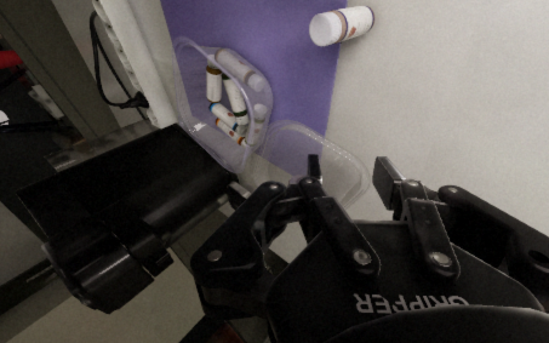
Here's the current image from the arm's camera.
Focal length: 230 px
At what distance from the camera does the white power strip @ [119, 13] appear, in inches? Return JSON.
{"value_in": 18}
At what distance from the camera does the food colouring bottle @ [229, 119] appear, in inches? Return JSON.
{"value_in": 16}
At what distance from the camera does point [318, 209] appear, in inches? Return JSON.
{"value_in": 4}
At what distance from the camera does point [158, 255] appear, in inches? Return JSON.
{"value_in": 18}
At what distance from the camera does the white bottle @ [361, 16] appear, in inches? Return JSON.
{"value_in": 7}
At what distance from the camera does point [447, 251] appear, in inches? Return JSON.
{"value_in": 3}
